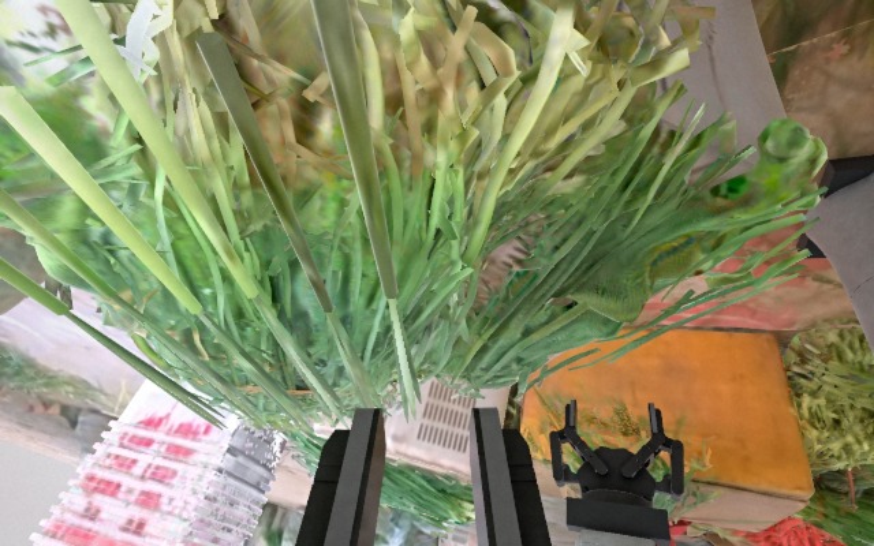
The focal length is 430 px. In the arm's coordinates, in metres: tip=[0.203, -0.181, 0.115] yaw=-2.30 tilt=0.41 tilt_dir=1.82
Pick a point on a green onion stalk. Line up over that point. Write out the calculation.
Green onion stalk: pixel (37, 234)
Spot straight below the gripper: (485, 206)
Offset right in the image ≈ -0.149 m
Offset up in the image ≈ 0.010 m, ignoring height (the point only appears below the landing spot because of the viewpoint)
Image right, in the arm's axes = (cos(yaw), sin(yaw)) = (cos(-2.30), sin(-2.30)) = (-0.666, -0.746)
Image up, in the arm's axes = (-sin(yaw), cos(yaw)) = (0.746, -0.666)
Move = offset right * image right + offset up * image up = -0.149 * (-0.666, -0.746) + 0.010 * (0.746, -0.666) = (0.107, 0.104) m
Target = tip + move = (0.203, -0.181) + (0.107, 0.104) = (0.310, -0.077) m
Length of the move = sqrt(0.107^2 + 0.104^2) = 0.149 m
Lined up before the move (within 0.02 m)? 0.149 >= 0.02, so no
